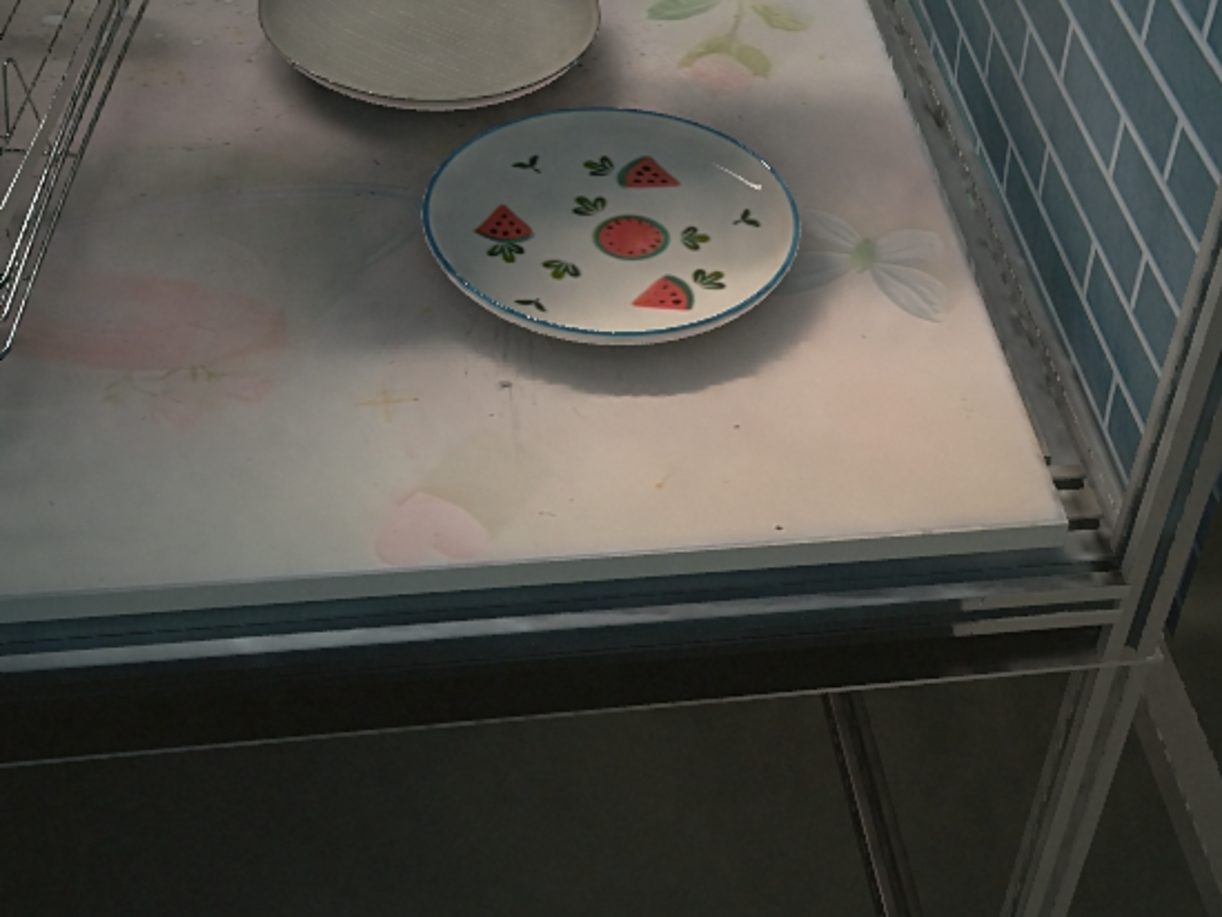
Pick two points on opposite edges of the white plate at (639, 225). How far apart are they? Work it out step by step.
True span ≈ 20.8 cm
Edges: (422, 225), (800, 225)
Span in pixels = 800 − 422 = 378 px
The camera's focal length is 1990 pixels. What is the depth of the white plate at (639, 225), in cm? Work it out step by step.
Depth = focal length × true span / span in pixels = 1990 × 20.8 / 378 = 109.5 cm
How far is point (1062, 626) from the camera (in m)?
1.018
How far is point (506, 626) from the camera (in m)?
0.937
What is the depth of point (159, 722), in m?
0.951
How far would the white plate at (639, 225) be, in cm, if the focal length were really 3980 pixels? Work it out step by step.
Depth = focal length × true span / span in pixels = 3980 × 20.8 / 378 = 219.0 cm
